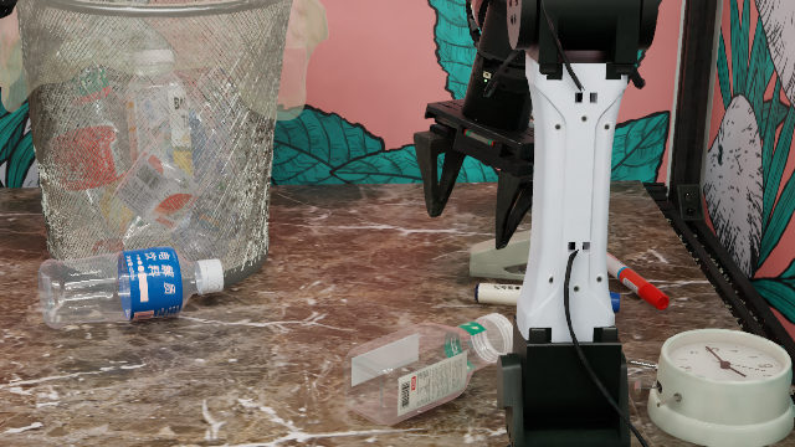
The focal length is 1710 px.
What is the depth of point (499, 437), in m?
1.365
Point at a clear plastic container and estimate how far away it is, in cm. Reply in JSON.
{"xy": [425, 356], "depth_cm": 138.0}
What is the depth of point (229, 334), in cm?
153.8
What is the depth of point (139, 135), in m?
1.535
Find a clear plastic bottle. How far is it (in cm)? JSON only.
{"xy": [128, 287], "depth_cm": 152.5}
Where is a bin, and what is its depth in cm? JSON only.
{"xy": [246, 267], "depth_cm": 165.3}
